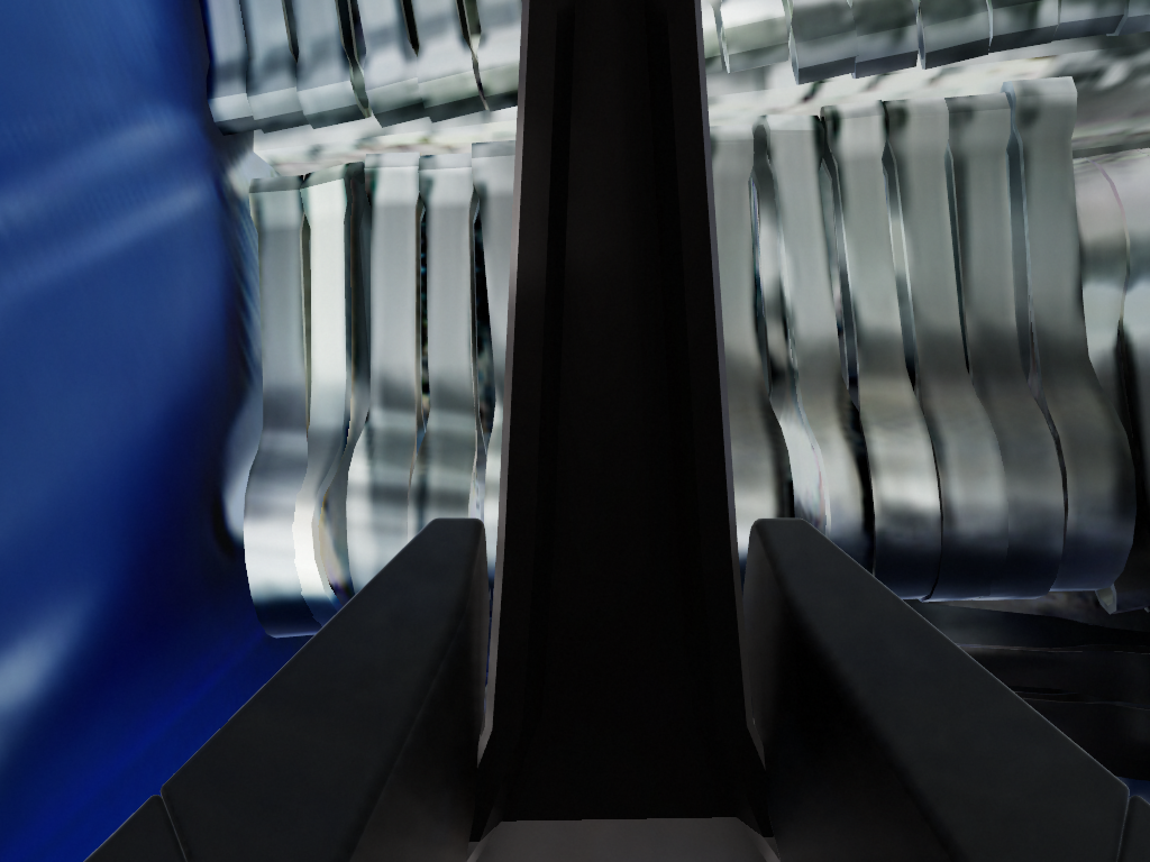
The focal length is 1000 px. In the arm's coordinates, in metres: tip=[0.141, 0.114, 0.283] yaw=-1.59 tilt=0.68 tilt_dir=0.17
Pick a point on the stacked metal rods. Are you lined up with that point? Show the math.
Stacked metal rods: pixel (1003, 516)
Going straight down, the gripper lands at: (686, 573)
Error right in the image ≈ 0.080 m
Error up in the image ≈ 0.014 m
Image right, in the arm's axes = (cos(yaw), sin(yaw)) = (cos(-1.59), sin(-1.59)) = (-0.019, -1.000)
Image up, in the arm's axes = (-sin(yaw), cos(yaw)) = (1.000, -0.019)
Move = error right × image right + error up × image up = 0.080 × (-0.019, -1.000) + 0.014 × (1.000, -0.019) = (0.012, -0.080) m
Goal = tip + move = (0.141, 0.114) + (0.012, -0.080) = (0.153, 0.034) m
Distance to move = √(0.012² + (-0.080)²) = 0.081 m
Lined up (within 0.02 m)? 0.081 ≥ 0.02, so no
